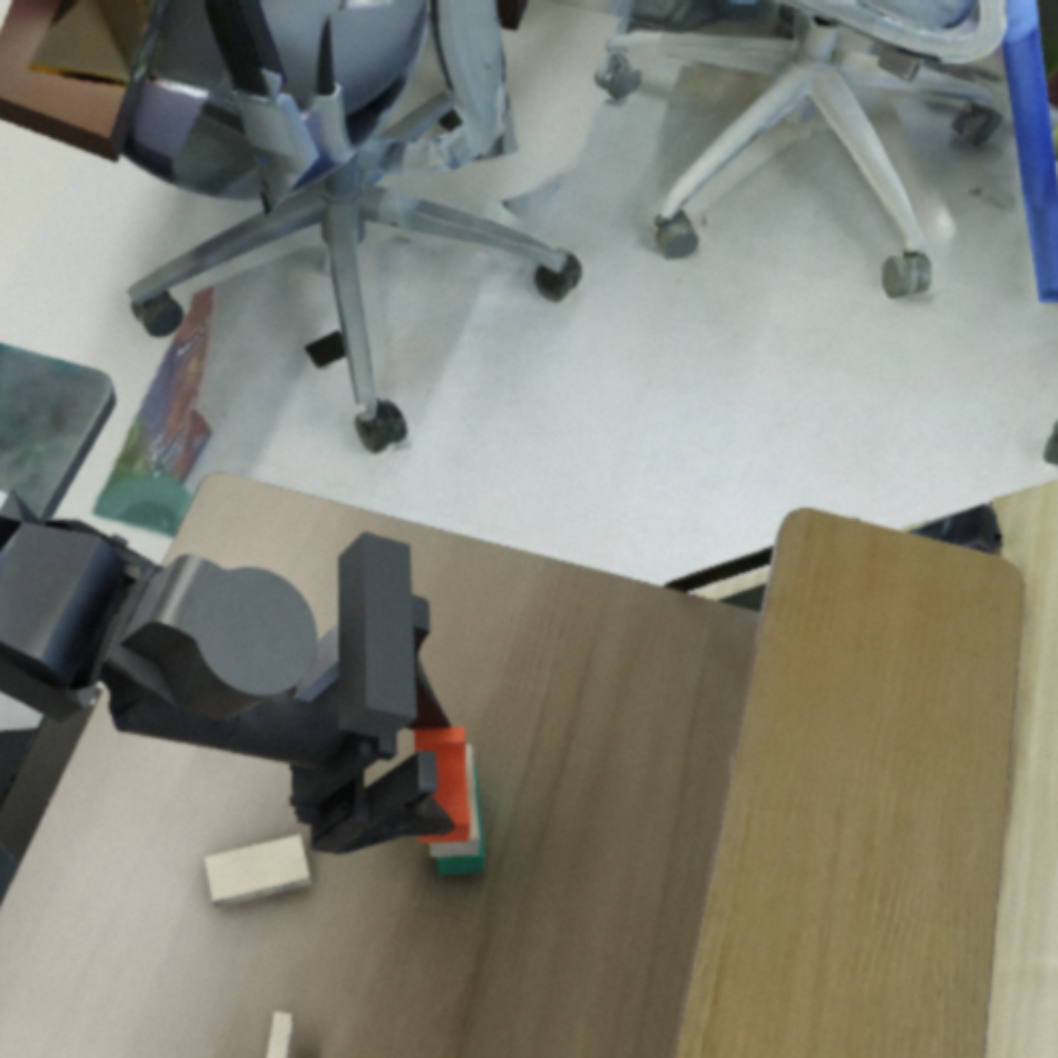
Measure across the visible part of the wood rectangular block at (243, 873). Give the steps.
Actual size ≈ 6.0 cm
Opposite edges: (209, 882), (306, 859)
Apparent size = sqrt((306 - 209)^2 + (882 - 859)^2) = 100 px
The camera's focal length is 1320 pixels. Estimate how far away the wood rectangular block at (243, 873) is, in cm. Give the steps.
Depth = focal length * actual size / apparent size = 1320 * 6.0 / 100 = 79.2 cm
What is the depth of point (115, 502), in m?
1.781
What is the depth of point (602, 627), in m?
0.912
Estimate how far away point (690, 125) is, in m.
2.172
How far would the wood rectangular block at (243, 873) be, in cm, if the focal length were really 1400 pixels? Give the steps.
Depth = focal length * actual size / apparent size = 1400 * 6.0 / 100 = 84.0 cm
